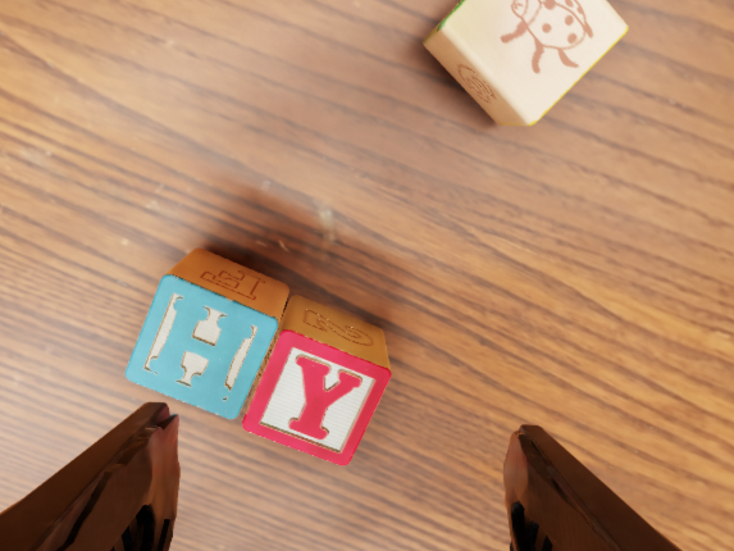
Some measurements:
The range from the camera to the alphabet block at pixel <328, 351> is fourteen centimetres.
The blue topped block at pixel <226, 314> lies at roughly fourteen centimetres from the camera.
In camera coordinates, point <407, 379> has a depth of eighteen centimetres.
Relative to the camera, point <443, 186> sits at a depth of seventeen centimetres.
Comparing point <409, 464> and point <395, 109>, the smaller distance from the camera belongs to point <395, 109>.
The camera sees point <64, 265> at a depth of seventeen centimetres.
The real-world distance between the alphabet block at pixel <328, 351> and the blue topped block at pixel <226, 314> is approximately three centimetres.
